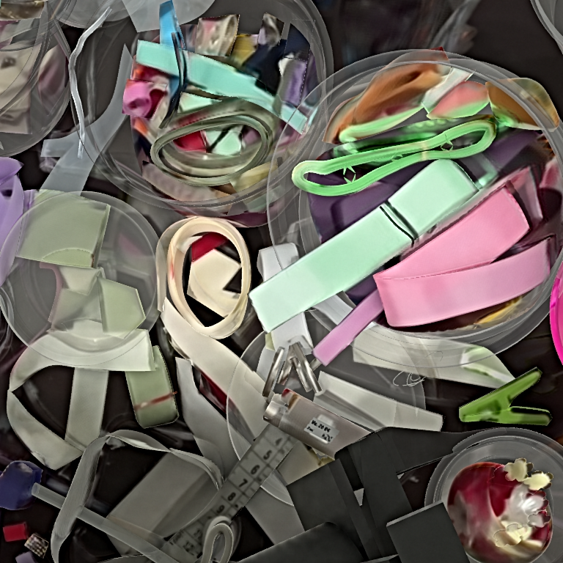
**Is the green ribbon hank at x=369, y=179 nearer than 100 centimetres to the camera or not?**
yes

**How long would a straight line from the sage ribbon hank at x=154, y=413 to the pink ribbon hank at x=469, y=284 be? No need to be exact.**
23 centimetres

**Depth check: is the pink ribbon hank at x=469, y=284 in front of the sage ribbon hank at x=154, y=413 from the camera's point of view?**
yes

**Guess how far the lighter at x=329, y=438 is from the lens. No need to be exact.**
57 centimetres

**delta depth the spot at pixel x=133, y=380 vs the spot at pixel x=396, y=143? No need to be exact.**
13 centimetres

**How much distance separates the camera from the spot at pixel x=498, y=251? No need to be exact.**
47 centimetres

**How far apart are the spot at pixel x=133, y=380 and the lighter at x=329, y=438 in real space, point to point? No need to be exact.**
13 centimetres

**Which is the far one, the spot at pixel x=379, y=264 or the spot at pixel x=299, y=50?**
the spot at pixel x=299, y=50

